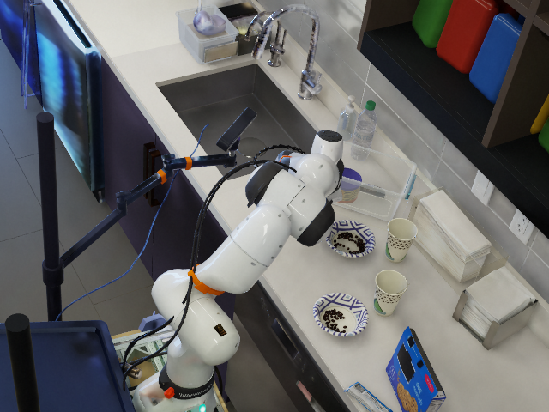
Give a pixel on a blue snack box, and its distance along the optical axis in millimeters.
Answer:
(423, 394), 2128 millimeters

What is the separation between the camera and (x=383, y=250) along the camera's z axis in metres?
2.633

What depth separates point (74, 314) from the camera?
3412 mm

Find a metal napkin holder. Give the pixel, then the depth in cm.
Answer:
[515,324], 240.9 cm

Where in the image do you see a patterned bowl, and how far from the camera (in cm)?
[358, 229], 265.1 cm

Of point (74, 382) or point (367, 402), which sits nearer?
point (74, 382)

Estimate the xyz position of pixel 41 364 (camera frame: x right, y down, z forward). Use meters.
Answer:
(-0.540, 0.367, 2.069)

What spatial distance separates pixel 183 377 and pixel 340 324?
54.3 cm

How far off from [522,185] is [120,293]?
6.630 feet

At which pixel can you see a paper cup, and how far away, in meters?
[406, 228], 2.588 meters

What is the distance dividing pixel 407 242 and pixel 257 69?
107.0cm

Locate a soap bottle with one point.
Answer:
(348, 113)

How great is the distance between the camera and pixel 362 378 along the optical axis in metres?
2.293

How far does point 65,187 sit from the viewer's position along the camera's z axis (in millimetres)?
3903

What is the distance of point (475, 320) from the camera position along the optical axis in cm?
241.6

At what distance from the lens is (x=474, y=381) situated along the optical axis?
91.54 inches

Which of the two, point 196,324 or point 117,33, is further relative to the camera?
point 117,33

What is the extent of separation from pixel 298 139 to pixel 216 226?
55.4 cm

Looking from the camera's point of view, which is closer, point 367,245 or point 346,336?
point 346,336

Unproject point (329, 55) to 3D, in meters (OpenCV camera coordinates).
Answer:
(0.187, -0.510, 3.022)

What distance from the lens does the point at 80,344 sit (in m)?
2.123

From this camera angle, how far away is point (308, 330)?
2386 millimetres
